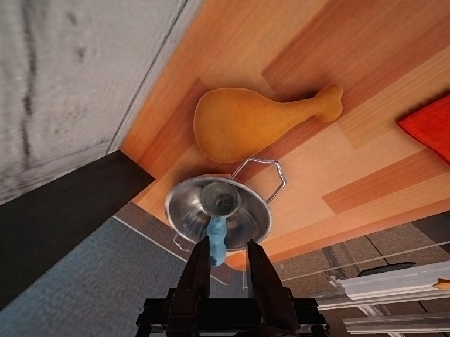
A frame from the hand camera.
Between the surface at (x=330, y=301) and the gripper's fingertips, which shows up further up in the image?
the gripper's fingertips
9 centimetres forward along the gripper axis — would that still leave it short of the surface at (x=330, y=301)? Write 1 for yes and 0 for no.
0
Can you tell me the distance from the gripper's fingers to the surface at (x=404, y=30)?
around 17.2 centimetres
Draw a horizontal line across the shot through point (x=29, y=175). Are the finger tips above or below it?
below
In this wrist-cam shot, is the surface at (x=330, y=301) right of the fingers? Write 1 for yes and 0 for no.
1
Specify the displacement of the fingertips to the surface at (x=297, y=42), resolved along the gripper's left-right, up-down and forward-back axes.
right: 4.0 centimetres, then up: 14.4 centimetres, then forward: 1.6 centimetres
